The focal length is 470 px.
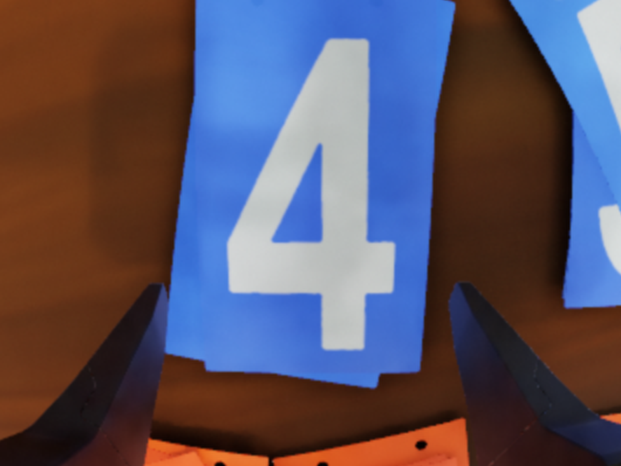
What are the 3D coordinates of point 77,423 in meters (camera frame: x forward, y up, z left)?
(0.086, -0.040, 0.049)

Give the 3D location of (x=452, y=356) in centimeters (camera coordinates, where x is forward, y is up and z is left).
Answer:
(17.2, -4.7, -5.5)

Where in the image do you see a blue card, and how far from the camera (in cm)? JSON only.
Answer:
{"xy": [606, 42], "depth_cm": 14.1}

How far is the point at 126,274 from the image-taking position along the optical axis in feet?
0.538

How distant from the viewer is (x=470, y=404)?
4.91 inches

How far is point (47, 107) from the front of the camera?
0.151 metres

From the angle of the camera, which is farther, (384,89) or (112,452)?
(384,89)

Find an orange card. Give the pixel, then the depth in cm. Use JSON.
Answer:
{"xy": [388, 451], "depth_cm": 17.7}

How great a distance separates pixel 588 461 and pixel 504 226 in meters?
0.101

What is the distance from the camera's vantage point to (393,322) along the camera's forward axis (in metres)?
0.164

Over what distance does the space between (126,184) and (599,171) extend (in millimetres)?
171

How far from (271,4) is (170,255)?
0.305ft

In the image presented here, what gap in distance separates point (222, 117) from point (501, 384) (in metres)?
0.115

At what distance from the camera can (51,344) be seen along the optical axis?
0.170m

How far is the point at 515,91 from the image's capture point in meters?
0.152

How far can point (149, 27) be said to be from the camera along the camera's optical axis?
0.146 metres

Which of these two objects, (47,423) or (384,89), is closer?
(47,423)

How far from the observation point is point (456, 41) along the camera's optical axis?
149 mm
